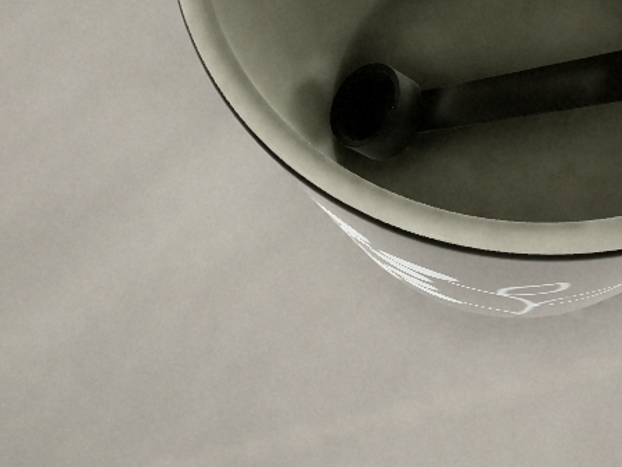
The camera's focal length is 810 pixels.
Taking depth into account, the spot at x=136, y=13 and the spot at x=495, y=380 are 124 mm apart.
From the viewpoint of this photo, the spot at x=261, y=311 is 183 mm away.
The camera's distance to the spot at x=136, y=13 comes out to 202 mm.
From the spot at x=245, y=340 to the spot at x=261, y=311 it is 7 mm.
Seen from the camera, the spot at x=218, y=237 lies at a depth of 188 mm.
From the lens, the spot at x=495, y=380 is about 170 mm away.
